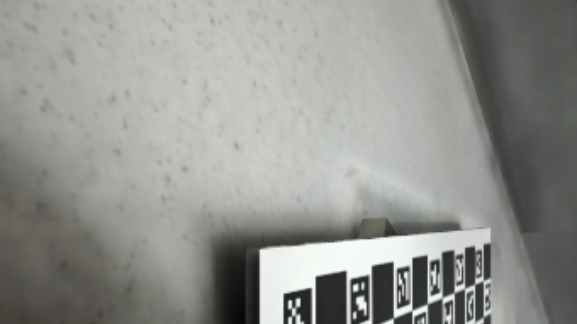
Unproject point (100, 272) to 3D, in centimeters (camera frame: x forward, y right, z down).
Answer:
(17.5, -5.8, 3.4)

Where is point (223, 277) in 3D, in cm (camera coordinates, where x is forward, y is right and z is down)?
(22.9, -2.6, 4.6)

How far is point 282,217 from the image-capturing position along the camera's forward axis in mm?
274

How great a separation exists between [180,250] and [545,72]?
20.50 inches

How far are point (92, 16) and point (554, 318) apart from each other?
0.929 m

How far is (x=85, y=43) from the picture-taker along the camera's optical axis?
182 millimetres

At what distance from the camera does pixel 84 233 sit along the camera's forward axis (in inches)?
6.76

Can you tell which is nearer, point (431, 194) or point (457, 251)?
point (457, 251)

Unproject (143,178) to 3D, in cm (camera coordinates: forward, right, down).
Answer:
(19.7, -4.9, 0.6)

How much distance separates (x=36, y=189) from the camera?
0.159 metres

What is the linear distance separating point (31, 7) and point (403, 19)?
341mm

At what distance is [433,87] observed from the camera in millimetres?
515

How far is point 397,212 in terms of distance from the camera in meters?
0.408

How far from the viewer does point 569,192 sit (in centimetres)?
73.3

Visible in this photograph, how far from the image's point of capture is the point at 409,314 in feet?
1.109

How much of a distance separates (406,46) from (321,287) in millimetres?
268

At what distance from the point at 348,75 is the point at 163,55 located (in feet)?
0.548

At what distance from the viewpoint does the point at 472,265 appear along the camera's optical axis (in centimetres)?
46.7

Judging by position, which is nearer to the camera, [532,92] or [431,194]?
[431,194]

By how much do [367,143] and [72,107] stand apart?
0.754 feet

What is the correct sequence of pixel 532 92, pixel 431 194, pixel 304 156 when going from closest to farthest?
pixel 304 156 < pixel 431 194 < pixel 532 92

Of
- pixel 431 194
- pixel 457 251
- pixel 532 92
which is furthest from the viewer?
pixel 532 92
